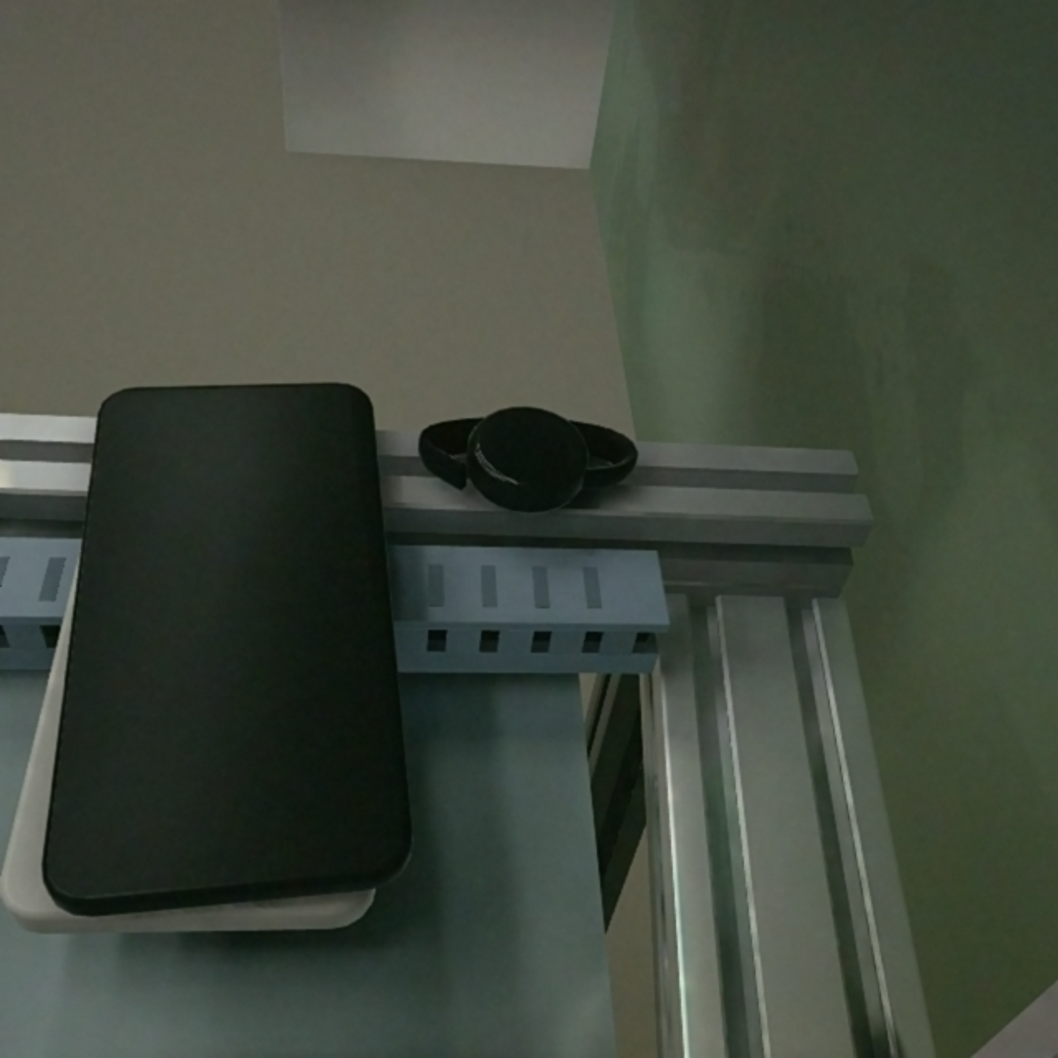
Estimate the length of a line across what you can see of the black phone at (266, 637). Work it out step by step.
True size ≈ 7.3 cm
Edge pixels: (68, 656), (393, 626)
Apparent size = sqrt((393 - 68)^2 + (656 - 626)^2) = 326 px
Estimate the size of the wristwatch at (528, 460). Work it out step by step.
True size ≈ 5.5 cm
Edge pixels: (423, 429), (613, 485)
Apparent size = sqrt((613 - 423)^2 + (485 - 429)^2) = 198 px
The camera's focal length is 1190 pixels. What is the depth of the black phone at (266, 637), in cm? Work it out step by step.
Distance = focal length * true size / apparent size = 1190 * 7.3 / 326 = 26.6 cm
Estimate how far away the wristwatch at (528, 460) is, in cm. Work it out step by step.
Distance = focal length * true size / apparent size = 1190 * 5.5 / 198 = 33.1 cm
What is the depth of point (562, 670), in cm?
32.9
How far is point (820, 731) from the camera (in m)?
0.342
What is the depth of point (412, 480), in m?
0.330
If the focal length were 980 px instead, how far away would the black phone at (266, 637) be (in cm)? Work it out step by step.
Distance = focal length * true size / apparent size = 980 * 7.3 / 326 = 21.9 cm
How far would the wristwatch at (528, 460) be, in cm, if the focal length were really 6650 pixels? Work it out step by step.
Distance = focal length * true size / apparent size = 6650 * 5.5 / 198 = 184.7 cm
